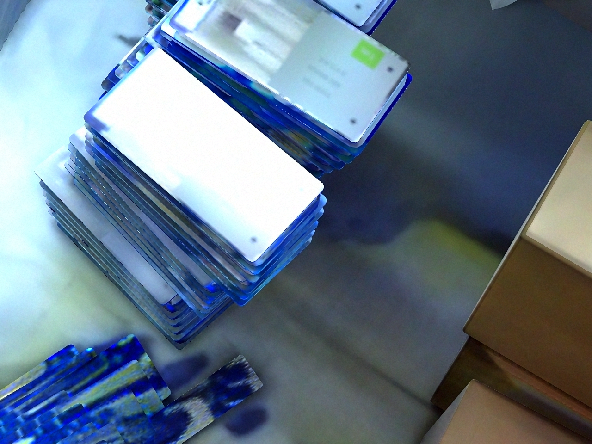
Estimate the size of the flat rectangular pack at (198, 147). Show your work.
Physical span ≈ 14.2 cm
Opposite edges: (119, 80), (289, 225)
Span in the image = √((289 - 119)² + (225 - 80)²) = 223 px
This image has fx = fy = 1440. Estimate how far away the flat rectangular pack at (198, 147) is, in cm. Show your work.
Depth = focal length · physical span / span in the image = 1440 · 14.2 / 223 = 91.7 cm
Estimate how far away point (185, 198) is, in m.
0.88
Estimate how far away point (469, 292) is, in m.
1.13
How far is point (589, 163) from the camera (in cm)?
80.4
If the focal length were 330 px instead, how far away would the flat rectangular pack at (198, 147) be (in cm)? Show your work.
Depth = focal length · physical span / span in the image = 330 · 14.2 / 223 = 21.0 cm
